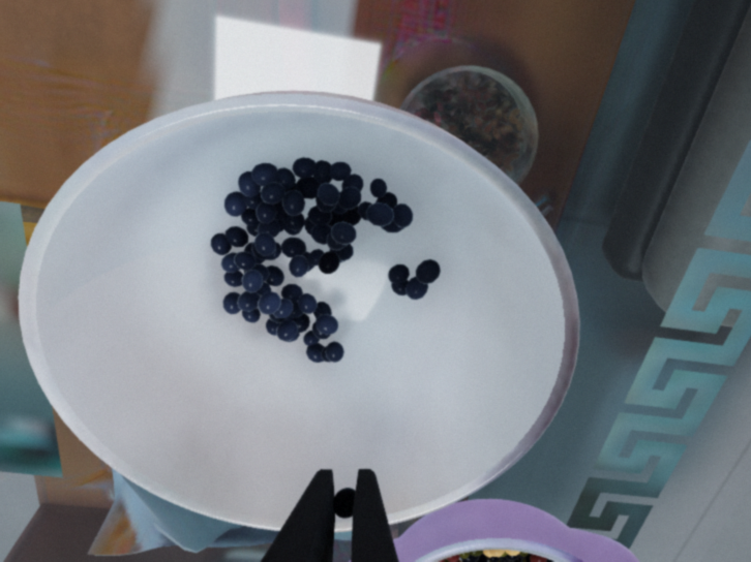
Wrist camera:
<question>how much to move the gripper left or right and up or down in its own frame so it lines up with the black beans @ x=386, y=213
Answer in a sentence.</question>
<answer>Move the gripper 0.3 inches right and 1.8 inches up.</answer>
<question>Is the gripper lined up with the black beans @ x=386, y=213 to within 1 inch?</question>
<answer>No.</answer>
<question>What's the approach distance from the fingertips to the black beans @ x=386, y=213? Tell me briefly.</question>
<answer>Looks like 1.9 inches.</answer>
